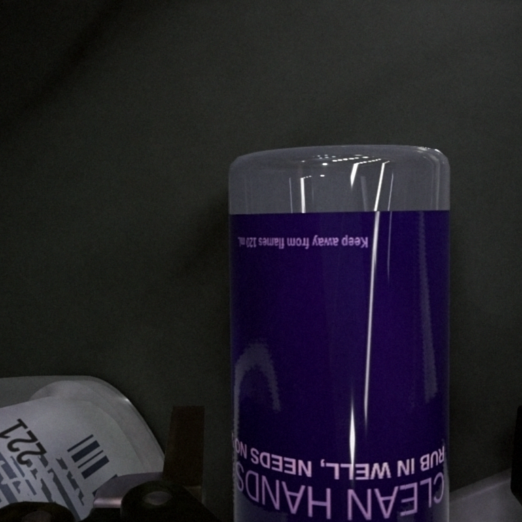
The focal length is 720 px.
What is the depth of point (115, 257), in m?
0.209
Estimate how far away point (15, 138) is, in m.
0.218
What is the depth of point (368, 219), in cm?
13.5
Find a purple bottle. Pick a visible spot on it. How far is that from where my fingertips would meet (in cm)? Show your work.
Where the fingertips would meet: pixel (350, 433), depth: about 16.9 cm
Purple bottle: pixel (366, 325), depth: about 13.6 cm
Ahead = object depth - fingertip depth = 13.6 - 16.9 = -3.3 cm
Right of the fingertips: about -0.4 cm
Down from the fingertips: about -2.8 cm
Total distance = sqrt(ahead^2 + right^2 + down^2) = sqrt((-3.3)^2 + (-0.4)^2 + (-2.8)^2) = 4.3 cm
